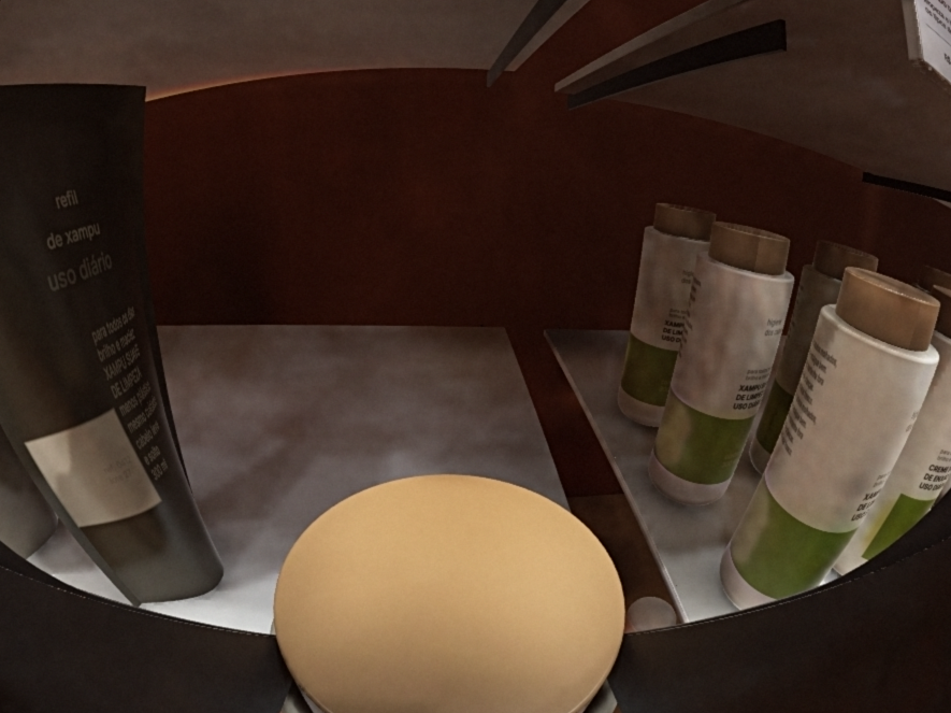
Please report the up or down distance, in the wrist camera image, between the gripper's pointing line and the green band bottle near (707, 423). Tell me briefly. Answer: Moving 14 mm up aligns it.
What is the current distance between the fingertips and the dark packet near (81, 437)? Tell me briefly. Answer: 143 mm, roughly.
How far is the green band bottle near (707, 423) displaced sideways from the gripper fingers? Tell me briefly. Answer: 145 mm right, more or less.
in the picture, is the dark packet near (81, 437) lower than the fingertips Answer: No.
